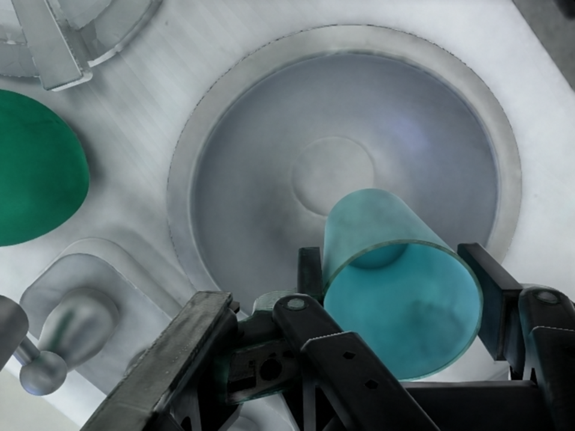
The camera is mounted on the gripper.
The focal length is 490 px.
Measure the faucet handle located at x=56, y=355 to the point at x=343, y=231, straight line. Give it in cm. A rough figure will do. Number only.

12

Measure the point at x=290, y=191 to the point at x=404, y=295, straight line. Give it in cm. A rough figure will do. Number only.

12

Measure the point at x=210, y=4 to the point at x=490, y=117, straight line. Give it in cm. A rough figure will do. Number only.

13

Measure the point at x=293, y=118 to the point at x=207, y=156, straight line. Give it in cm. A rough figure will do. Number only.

6

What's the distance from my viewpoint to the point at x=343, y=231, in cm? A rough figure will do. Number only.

17

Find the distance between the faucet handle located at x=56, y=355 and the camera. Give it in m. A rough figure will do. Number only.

0.19

